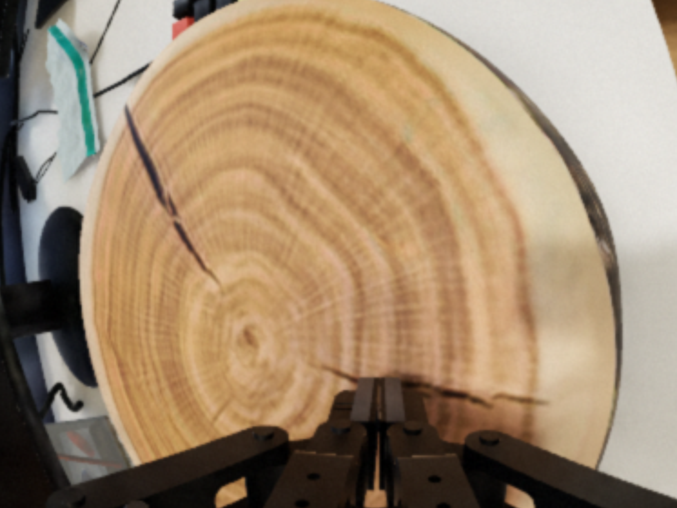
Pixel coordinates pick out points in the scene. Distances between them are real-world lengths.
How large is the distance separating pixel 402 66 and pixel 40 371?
26.89 inches

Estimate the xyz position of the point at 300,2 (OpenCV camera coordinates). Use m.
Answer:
(-0.018, -0.107, 0.182)

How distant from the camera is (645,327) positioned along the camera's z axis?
0.17m

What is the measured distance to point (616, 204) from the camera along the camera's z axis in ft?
0.57

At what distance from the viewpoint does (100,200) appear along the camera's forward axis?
11.11 inches

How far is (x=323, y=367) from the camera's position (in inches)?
7.18

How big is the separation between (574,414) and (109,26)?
50.2 centimetres

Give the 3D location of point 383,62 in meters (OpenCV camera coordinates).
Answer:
(0.015, -0.069, 0.160)

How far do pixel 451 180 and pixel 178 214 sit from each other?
143mm

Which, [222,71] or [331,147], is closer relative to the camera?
[331,147]

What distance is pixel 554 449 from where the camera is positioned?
13.3 cm

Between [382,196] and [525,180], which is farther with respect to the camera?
[382,196]

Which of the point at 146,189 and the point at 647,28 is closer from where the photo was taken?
the point at 647,28

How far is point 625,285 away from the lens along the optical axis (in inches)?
6.89

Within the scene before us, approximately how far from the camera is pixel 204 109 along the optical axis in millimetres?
212

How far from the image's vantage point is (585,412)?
0.13m

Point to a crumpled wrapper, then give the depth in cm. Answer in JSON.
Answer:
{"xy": [73, 57], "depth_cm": 40.2}

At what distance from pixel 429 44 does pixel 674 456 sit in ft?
0.68
